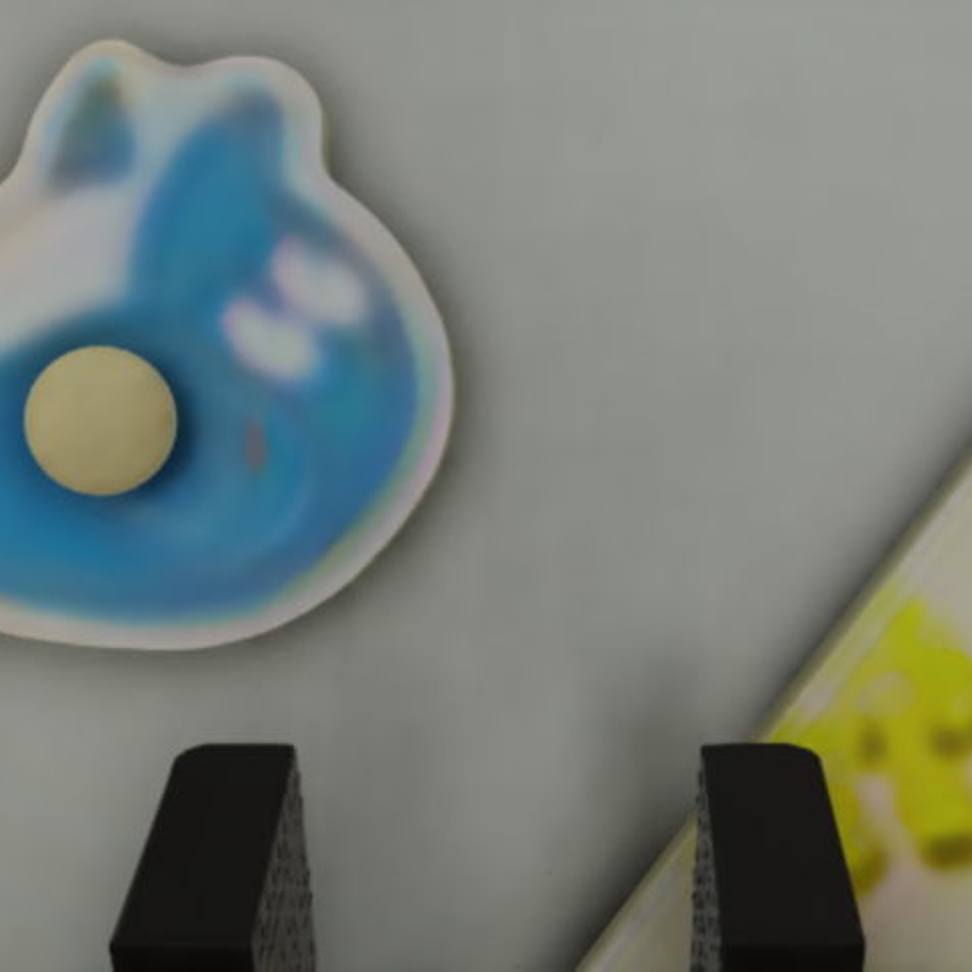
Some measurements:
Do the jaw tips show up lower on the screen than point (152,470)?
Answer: Yes.
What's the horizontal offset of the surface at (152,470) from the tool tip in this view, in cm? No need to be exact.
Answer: Left 3 cm.
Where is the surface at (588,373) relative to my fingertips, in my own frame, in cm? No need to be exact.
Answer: Right 1 cm; up 1 cm; forward 6 cm.
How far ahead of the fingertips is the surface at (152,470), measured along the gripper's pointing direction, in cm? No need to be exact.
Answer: 4 cm.
